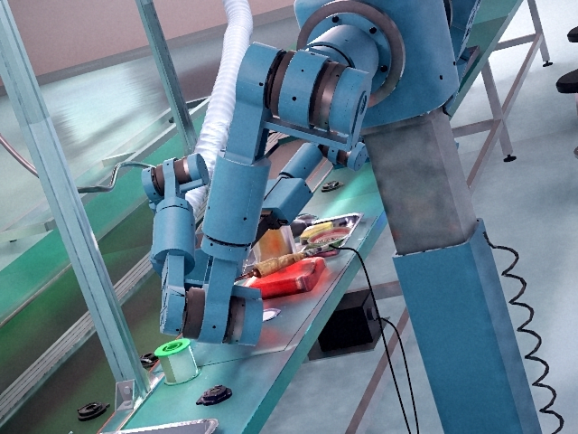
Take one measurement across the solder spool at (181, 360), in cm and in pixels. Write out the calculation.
Physical size ~ 5.6 cm
Edge pixels: (161, 367), (193, 357)
Size in pixels = sqrt((193 - 161)**2 + (367 - 357)**2) = 34 px
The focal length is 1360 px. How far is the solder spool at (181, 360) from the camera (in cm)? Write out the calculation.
Depth = focal length * physical size / size in pixels = 1360 * 5.6 / 34 = 224.0 cm
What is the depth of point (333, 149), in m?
2.650
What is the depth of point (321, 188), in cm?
334.6
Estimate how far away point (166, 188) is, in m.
2.231
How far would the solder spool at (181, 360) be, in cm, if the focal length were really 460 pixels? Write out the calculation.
Depth = focal length * physical size / size in pixels = 460 * 5.6 / 34 = 75.8 cm
